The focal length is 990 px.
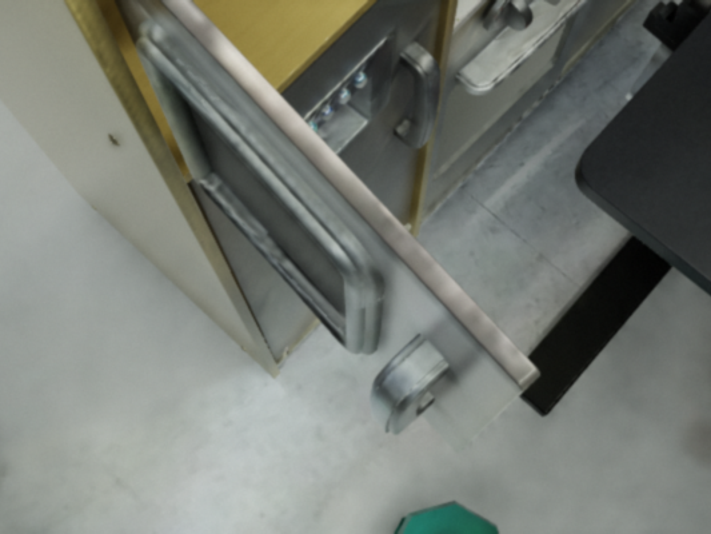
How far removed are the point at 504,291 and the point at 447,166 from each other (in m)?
0.205

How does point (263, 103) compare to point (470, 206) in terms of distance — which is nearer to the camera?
point (263, 103)

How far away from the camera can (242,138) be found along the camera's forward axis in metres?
0.389

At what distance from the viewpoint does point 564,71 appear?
1413 millimetres

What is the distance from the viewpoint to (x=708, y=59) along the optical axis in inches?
26.59

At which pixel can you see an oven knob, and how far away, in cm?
(516, 19), 89.4 cm

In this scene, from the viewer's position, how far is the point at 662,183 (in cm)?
65.1

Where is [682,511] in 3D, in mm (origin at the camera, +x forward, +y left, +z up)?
(1280, -425, -319)

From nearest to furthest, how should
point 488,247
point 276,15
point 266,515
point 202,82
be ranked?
1. point 202,82
2. point 276,15
3. point 266,515
4. point 488,247

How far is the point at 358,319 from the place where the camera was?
44.2cm

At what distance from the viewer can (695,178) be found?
652mm

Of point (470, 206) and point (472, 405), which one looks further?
point (470, 206)

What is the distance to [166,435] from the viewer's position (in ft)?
4.299

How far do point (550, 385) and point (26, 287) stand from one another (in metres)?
0.720

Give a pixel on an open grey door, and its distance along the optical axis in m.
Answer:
(391, 277), 0.372 m

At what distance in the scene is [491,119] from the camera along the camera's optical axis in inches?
50.78

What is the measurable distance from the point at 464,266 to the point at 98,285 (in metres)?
0.505

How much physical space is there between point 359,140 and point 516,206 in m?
0.569

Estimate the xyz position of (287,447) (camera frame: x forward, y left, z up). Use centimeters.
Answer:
(130.5, 8.9, -23.8)
